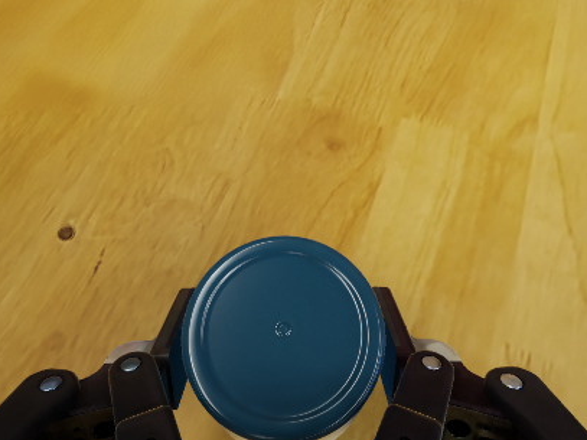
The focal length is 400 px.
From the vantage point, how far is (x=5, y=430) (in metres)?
0.087

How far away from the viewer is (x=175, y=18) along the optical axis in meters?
0.273

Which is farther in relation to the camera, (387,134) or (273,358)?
(387,134)

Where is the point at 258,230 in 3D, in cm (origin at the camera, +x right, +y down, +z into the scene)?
(-1.8, 0.5, 21.0)

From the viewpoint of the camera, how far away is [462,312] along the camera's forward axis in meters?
0.193

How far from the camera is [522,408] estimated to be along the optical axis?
0.300ft

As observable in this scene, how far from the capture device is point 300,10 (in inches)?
10.87

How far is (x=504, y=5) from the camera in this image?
0.279 m

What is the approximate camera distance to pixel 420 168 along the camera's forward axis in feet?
0.740

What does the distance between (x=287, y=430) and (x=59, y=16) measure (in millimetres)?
303

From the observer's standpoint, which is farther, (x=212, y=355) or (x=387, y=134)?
(x=387, y=134)

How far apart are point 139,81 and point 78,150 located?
58 mm

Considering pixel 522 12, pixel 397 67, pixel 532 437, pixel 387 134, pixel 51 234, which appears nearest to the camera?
pixel 532 437

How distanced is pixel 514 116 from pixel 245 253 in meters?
0.205

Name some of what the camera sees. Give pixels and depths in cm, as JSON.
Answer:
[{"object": "blue cup", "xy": [302, 364], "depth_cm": 10.4}]

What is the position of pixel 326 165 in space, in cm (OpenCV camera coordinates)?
(1.9, -3.1, 22.6)

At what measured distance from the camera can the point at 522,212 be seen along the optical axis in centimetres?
21.5

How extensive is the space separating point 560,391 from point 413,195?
112 mm
